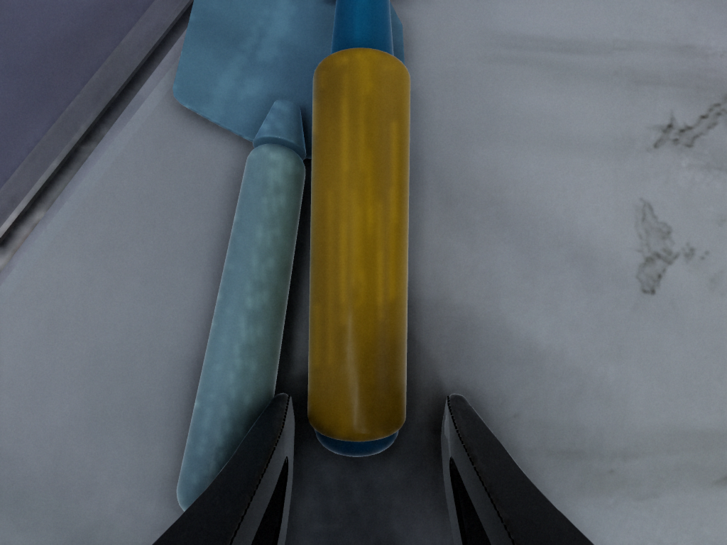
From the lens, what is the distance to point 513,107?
0.405ft

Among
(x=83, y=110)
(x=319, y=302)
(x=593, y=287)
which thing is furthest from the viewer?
(x=83, y=110)

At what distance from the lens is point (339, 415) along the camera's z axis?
81mm

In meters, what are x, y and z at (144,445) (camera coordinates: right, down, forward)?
(-0.062, 0.049, 0.103)

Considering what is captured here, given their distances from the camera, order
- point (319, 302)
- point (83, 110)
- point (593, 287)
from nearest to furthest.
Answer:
point (319, 302) < point (593, 287) < point (83, 110)

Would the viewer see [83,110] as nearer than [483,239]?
No

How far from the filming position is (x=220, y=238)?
11.4 cm

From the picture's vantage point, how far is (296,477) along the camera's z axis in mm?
102

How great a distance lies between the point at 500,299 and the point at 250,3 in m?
0.129

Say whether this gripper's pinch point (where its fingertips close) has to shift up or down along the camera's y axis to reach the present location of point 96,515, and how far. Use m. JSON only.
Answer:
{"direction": "down", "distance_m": 0.029}

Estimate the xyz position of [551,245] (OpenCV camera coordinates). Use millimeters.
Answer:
(59, -9, 115)

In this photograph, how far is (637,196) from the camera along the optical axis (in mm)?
118

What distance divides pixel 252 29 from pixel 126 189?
0.223ft

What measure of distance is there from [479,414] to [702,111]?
0.128 m

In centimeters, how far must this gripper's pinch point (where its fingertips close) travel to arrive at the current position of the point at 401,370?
2.1

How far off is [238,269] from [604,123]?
0.419 feet

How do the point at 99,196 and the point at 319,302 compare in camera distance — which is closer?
the point at 319,302

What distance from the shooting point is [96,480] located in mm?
101

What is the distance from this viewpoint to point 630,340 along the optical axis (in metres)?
0.109

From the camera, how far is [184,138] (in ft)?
0.394

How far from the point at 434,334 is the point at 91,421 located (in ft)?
0.337

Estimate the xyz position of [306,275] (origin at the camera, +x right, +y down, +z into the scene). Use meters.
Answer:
(-0.018, 0.001, 0.112)

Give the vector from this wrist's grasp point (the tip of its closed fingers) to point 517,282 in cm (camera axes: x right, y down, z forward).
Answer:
(4.6, -3.4, 1.3)

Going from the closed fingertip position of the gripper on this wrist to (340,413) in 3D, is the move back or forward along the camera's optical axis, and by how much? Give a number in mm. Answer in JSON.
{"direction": "back", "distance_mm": 18}

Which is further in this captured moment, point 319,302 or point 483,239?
point 483,239

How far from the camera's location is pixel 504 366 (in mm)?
108

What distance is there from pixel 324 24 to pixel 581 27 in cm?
9.2
